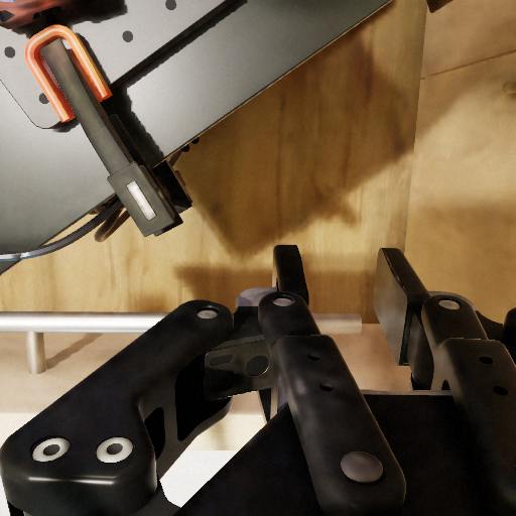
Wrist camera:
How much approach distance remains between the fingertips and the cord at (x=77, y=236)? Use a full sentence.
In the pointing direction, the distance still to close between the jaws and the cord at (x=77, y=236) is 108 mm.
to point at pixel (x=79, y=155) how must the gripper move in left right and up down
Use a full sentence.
Lining up the fingers on pixel (x=79, y=155) means moving them 118 mm to the left and 14 mm up.
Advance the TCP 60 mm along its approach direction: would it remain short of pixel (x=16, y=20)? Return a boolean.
True
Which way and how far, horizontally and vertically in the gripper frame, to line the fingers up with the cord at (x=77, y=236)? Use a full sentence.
The sideways and vertical offset from the gripper's axis to the cord at (x=77, y=236) is 123 mm to the left and 28 mm down.
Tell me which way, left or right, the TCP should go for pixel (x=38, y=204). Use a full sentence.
Relative to my fingers, pixel (x=38, y=204) is on my left.
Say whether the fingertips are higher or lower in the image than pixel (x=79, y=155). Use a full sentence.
The fingertips are lower in the image.
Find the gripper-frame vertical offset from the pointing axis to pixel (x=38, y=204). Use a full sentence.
The TCP, moving up or down in the tool frame to center on pixel (x=38, y=204), needs to go 11 mm down.
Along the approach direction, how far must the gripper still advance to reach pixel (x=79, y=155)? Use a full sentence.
The approach-axis offset between the TCP and pixel (x=79, y=155) is 116 mm.
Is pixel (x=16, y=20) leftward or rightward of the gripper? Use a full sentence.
To line up with pixel (x=16, y=20), the gripper must shift left.
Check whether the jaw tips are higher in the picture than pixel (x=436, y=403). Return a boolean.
True.
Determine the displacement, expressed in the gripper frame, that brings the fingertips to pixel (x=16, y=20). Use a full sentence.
In the gripper frame, the offset from the fingertips to pixel (x=16, y=20) is 134 mm to the left, 78 mm up and 104 mm forward.
